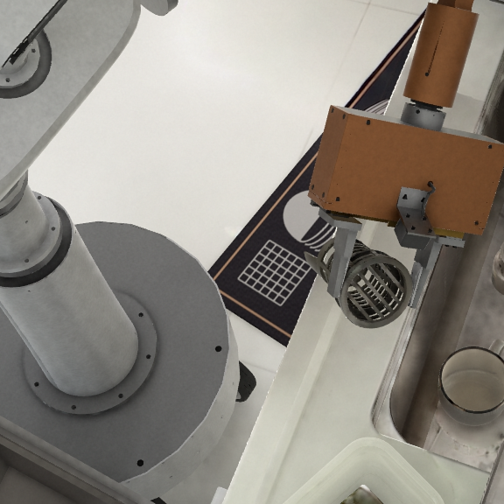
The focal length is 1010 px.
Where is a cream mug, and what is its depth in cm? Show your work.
Location: (483, 394)
Endpoints: (466, 347), (483, 424)
Span in the image = sqrt((483 - 466)**2 + (424 - 347)**2) = 79 px
Real span ~ 10.3 cm
Distance from the camera = focal length * real span / span in the image = 1010 * 10.3 / 79 = 131.7 cm
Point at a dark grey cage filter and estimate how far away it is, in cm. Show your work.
Location: (395, 280)
Endpoints: (362, 327), (388, 254)
Span in the image = sqrt((388 - 362)**2 + (327 - 254)**2) = 77 px
Real span ~ 7.1 cm
Distance from the camera = focal length * real span / span in the image = 1010 * 7.1 / 77 = 93.1 cm
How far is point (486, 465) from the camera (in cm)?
134.6
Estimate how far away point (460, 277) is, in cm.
147.2
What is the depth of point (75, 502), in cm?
160.0
